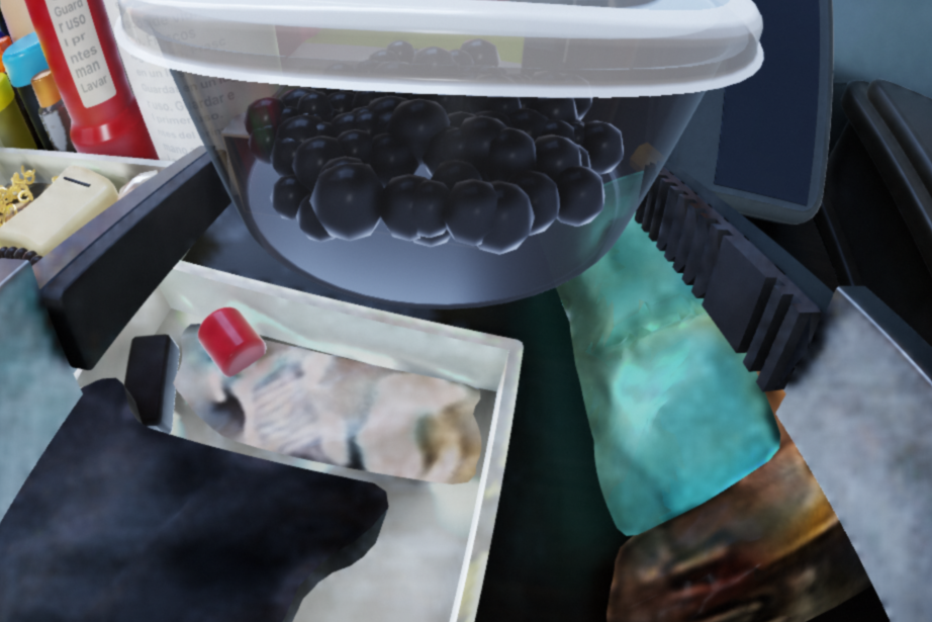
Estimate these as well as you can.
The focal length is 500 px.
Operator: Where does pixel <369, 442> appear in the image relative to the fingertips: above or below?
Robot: Below
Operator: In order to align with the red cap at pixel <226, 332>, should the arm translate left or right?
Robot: Left
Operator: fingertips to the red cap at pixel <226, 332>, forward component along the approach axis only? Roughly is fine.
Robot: ~0.02 meters
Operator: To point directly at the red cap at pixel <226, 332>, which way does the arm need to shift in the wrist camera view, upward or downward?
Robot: Down
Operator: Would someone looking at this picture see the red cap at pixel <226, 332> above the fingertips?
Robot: No
